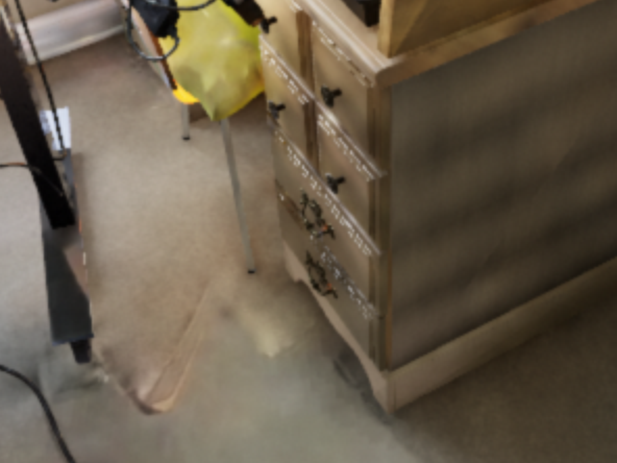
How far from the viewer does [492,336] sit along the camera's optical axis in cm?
163.6

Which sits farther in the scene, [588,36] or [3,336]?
[3,336]

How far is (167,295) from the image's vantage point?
1843 mm

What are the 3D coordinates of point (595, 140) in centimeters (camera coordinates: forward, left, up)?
(139.9, -43.3, 13.7)

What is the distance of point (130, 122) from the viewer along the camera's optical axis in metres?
2.193

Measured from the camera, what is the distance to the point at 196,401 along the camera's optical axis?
167.7 cm

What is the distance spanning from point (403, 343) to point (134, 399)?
0.513m

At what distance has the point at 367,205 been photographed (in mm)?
1271

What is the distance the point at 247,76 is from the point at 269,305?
1.658 feet

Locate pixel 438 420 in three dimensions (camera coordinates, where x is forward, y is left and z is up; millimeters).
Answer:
(1620, -227, -329)

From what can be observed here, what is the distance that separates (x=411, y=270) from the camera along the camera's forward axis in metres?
1.385

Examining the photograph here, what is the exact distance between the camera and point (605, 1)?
1.191m

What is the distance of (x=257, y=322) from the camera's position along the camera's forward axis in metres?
1.785

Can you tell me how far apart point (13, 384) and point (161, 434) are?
1.011 ft

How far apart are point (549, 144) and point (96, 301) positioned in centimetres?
95.1

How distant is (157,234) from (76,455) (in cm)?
51.1

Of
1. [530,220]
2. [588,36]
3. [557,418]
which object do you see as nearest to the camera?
[588,36]

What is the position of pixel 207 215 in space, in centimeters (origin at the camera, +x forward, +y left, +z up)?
(197.8, 21.4, 3.3)

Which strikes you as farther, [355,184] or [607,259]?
[607,259]

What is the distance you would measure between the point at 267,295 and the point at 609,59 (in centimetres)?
82.3

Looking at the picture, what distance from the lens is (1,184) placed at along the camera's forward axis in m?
2.080

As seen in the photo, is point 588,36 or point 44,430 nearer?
point 588,36

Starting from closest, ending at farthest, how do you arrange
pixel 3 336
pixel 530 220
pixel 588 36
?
1. pixel 588 36
2. pixel 530 220
3. pixel 3 336
